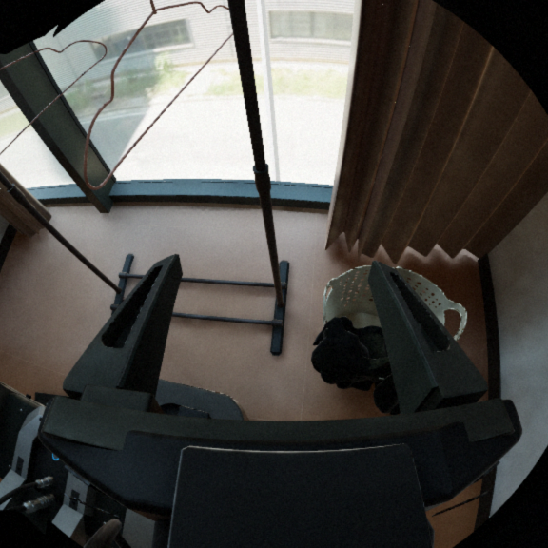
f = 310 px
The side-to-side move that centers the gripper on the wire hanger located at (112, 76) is seventeen centimetres to the left.
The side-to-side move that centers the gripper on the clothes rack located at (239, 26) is four centimetres to the left.
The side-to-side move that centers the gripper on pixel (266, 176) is one centimetre to the left.
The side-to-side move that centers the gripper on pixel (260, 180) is two centimetres to the left.
